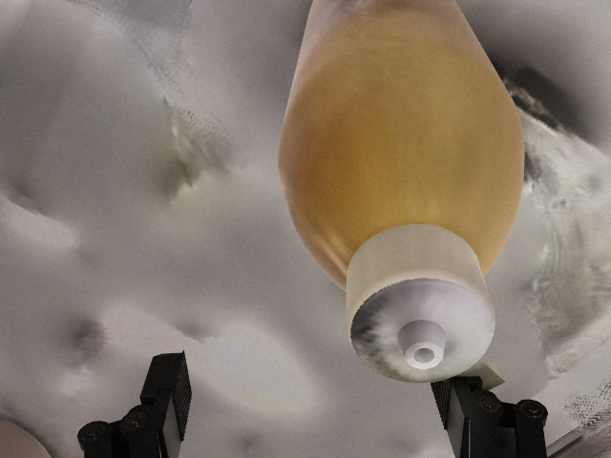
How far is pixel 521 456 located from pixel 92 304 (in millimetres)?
444

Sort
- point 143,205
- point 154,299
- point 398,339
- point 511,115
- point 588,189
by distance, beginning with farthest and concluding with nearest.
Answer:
point 154,299 → point 143,205 → point 588,189 → point 511,115 → point 398,339

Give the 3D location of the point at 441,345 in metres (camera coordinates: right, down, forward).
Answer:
(0.032, 0.028, 0.141)

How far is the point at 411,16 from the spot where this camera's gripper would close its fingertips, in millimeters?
134

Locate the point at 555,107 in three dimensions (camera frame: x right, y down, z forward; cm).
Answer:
(16.4, -8.0, 39.1)

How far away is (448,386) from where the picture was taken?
156 mm

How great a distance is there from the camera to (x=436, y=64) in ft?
0.62

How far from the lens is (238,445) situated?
1.989 feet

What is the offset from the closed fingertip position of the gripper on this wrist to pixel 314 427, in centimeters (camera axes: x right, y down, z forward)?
(0.7, 15.6, 40.8)

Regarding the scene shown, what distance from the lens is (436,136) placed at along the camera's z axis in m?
0.17

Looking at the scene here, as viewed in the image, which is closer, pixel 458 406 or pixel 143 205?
pixel 458 406

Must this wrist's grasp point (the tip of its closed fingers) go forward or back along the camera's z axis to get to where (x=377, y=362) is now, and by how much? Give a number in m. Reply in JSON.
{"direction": "back", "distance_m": 0.023}

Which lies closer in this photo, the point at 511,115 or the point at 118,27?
the point at 511,115

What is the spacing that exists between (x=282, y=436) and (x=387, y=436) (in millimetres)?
104

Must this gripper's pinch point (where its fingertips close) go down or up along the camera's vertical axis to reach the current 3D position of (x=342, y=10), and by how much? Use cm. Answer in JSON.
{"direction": "up", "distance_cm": 13.2}

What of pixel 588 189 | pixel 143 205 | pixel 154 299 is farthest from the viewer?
pixel 154 299

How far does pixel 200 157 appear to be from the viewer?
16.83 inches

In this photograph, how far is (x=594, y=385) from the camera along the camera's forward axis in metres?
0.49

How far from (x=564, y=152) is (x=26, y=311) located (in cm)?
45.3

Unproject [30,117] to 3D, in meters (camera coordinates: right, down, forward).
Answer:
(-0.193, -0.078, 0.418)

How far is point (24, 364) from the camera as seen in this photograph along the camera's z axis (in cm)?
55.9

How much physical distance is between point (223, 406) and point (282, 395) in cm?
6.0

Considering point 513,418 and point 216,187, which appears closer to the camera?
point 513,418

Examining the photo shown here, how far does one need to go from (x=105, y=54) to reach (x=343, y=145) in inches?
10.65

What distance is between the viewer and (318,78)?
0.668 ft

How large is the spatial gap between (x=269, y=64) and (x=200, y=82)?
0.05m

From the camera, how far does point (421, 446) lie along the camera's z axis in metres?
0.59
